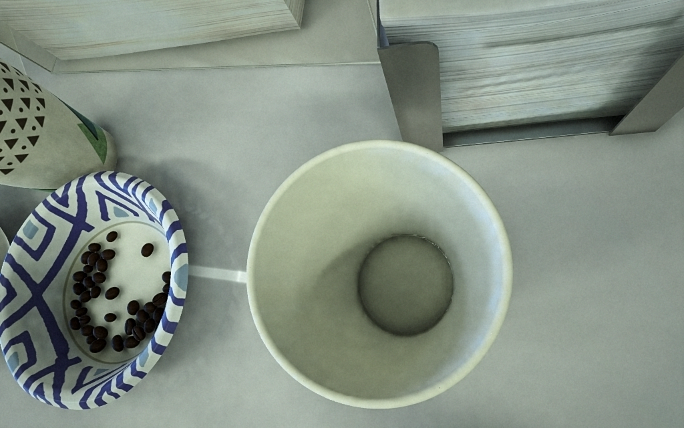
**Camera distance of the point at (48,377)? Measure in centimetres.**
Around 25.3 centimetres.

**If you measured from the camera, would the paper cup at (405,311) or the metal napkin holder at (414,76) be closer?**
The metal napkin holder.

**Determine whether the point at (303,246) is positioned at a distance of less than 8 centimetres from the camera.**
Nope.

**Need depth of the point at (231,265) from the camera. Measure in centimetres.**
Around 27.2 centimetres.

